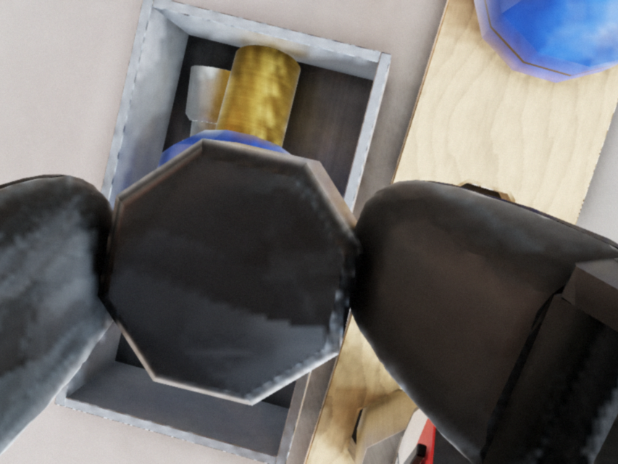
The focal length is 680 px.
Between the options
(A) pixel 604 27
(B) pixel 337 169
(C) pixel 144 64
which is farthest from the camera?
(B) pixel 337 169

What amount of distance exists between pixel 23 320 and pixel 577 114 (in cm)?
17.6

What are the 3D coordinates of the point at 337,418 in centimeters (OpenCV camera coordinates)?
(0.9, 5.9, 21.5)

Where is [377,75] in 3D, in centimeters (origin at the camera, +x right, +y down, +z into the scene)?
(1.9, -4.2, 18.4)

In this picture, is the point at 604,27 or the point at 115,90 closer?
the point at 604,27

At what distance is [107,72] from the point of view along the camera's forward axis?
23.4 centimetres

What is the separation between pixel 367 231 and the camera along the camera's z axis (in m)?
0.077

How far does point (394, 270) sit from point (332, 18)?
0.171 metres

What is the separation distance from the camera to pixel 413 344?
0.224ft

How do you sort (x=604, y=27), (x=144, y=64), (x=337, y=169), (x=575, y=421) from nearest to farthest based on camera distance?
1. (x=575, y=421)
2. (x=604, y=27)
3. (x=144, y=64)
4. (x=337, y=169)

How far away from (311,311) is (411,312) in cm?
1.1

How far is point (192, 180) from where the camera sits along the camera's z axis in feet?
0.240

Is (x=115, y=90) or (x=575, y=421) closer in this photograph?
(x=575, y=421)

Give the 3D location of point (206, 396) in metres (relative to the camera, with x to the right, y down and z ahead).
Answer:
(-0.034, 0.054, 0.227)

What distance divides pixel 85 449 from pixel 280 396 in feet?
0.245

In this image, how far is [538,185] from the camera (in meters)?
0.203

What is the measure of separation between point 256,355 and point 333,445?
0.152 m

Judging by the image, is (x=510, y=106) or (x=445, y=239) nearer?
(x=445, y=239)

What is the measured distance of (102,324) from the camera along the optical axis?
0.261ft

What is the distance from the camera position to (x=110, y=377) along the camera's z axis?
8.79 inches

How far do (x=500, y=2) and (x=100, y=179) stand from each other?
145 millimetres

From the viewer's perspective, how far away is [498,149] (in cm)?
20.3

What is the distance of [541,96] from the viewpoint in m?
0.201
